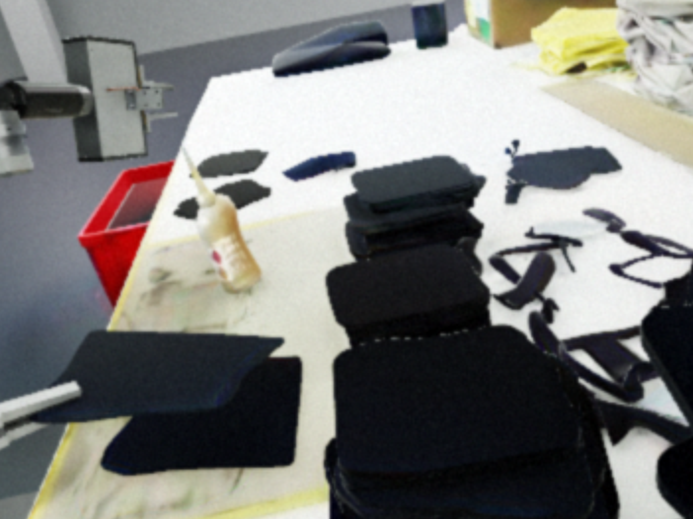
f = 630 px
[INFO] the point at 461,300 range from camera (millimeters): 549
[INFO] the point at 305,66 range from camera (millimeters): 1810
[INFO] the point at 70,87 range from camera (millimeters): 747
